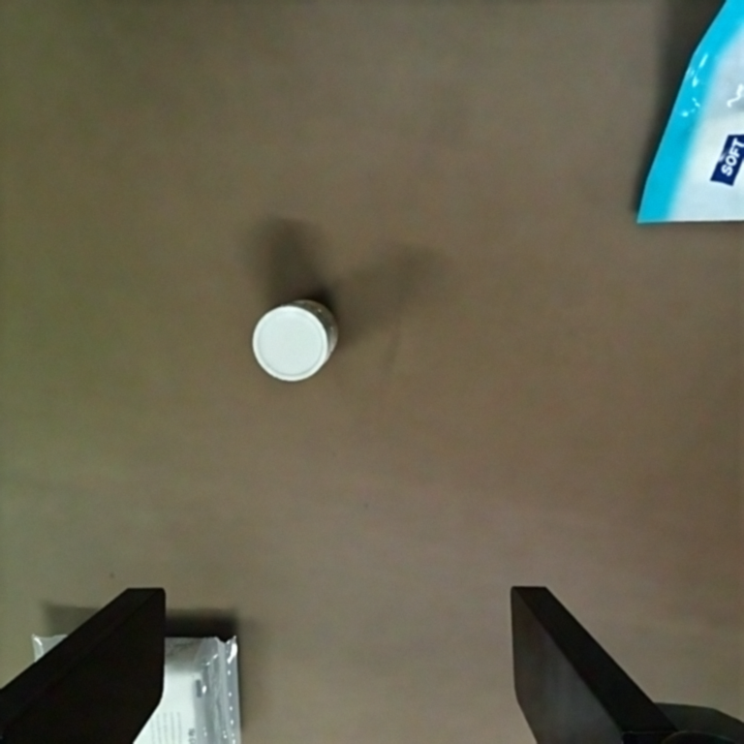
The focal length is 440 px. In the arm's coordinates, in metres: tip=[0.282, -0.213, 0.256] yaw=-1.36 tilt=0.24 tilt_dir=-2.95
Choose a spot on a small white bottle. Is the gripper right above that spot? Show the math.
Small white bottle: at (286, 335)
Where the gripper would land: (361, 408)
Offset right in the picture ≈ -0.030 m
Offset up in the picture ≈ 0.046 m
Picture right, in the arm's axes = (cos(yaw), sin(yaw)) = (cos(-1.36), sin(-1.36)) = (0.209, -0.978)
Picture up, in the arm's axes = (-sin(yaw), cos(yaw)) = (0.978, 0.209)
Move = offset right * picture right + offset up * picture up = -0.030 * (0.209, -0.978) + 0.046 * (0.978, 0.209) = (0.039, 0.039) m
Target = tip + move = (0.282, -0.213) + (0.039, 0.039) = (0.321, -0.174) m
Length of the move = sqrt(0.039^2 + 0.039^2) = 0.055 m
Lined up (within 0.02 m)? 0.055 >= 0.02, so no
